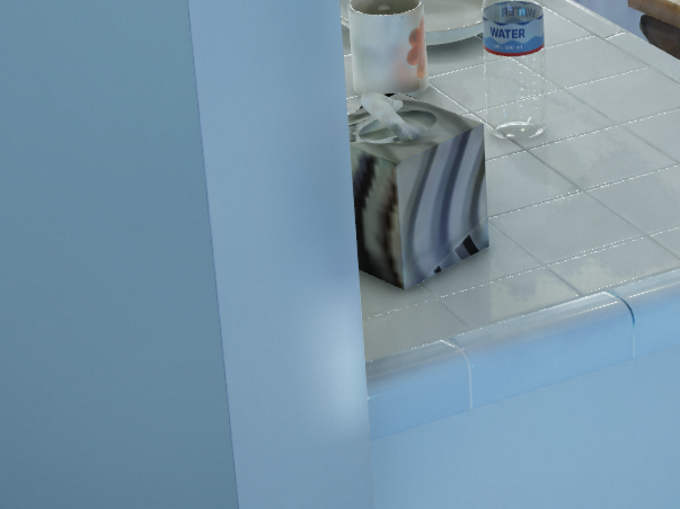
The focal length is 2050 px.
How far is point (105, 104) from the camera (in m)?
1.48
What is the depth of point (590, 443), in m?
1.84
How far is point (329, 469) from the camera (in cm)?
166.4
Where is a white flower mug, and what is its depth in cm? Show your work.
Pixel: (399, 50)
Edges: (350, 45), (426, 41)
Apparent size = sqrt((426 - 350)^2 + (45 - 41)^2) = 76 px
Real size ≈ 8.3 cm
Depth = focal length * real size / apparent size = 2050 * 8.3 / 76 = 223.9 cm
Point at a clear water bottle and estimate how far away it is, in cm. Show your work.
Pixel: (523, 117)
Edges: (484, 53), (545, 51)
Apparent size = sqrt((545 - 484)^2 + (53 - 51)^2) = 61 px
Real size ≈ 6.3 cm
Depth = focal length * real size / apparent size = 2050 * 6.3 / 61 = 211.7 cm
